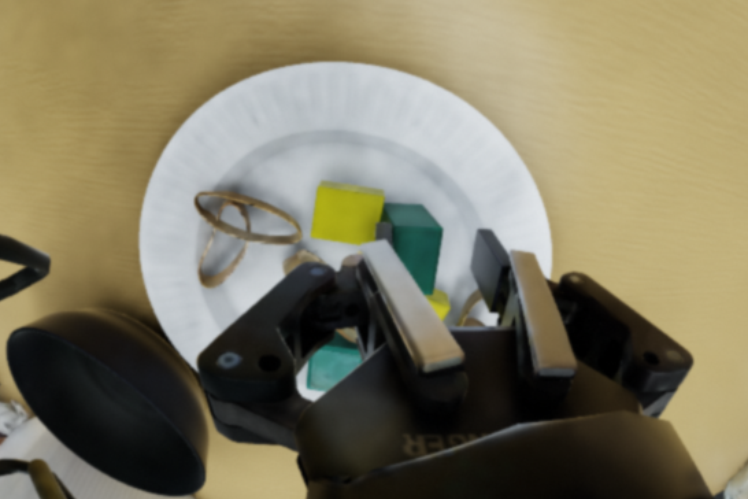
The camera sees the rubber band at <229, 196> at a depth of one hundred seventy-five millimetres.
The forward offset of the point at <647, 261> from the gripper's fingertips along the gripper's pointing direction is twenty-five millimetres.
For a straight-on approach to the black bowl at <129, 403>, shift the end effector two hundred thirty-five millimetres left and one hundred seventy millimetres down.
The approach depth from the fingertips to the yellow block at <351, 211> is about nine millimetres.
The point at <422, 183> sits thirty-three millimetres from the gripper's fingertips.
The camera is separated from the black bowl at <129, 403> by two hundred fifty-five millimetres.
